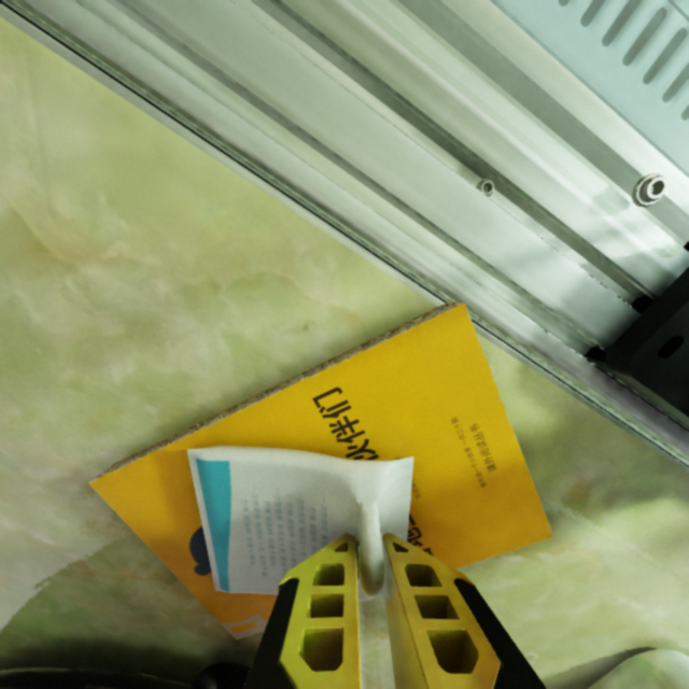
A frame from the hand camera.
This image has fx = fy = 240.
1. Depth estimate for the surface at column 624, row 280, please. Measure in cm.
About 11.5 cm.
2. Depth estimate for the surface at column 487, row 518, please. Measure in cm.
About 12.6 cm.
3. Depth estimate for the surface at column 250, row 254, please. Measure in cm.
About 10.7 cm.
4. Depth estimate for the surface at column 234, row 393, please. Measure in cm.
About 12.5 cm.
5. Depth estimate for the surface at column 663, row 546, please. Measure in cm.
About 14.7 cm.
6. Depth estimate for the surface at column 655, row 399, please. Measure in cm.
About 11.2 cm.
7. What's the distance to the surface at column 262, row 295 from the camera position? Measure in cm.
The camera is 11.2 cm from the surface at column 262, row 295.
8. In the actual world, the surface at column 262, row 295 is how far from the surface at column 234, row 393? Measure in cm.
Roughly 5.5 cm in a straight line.
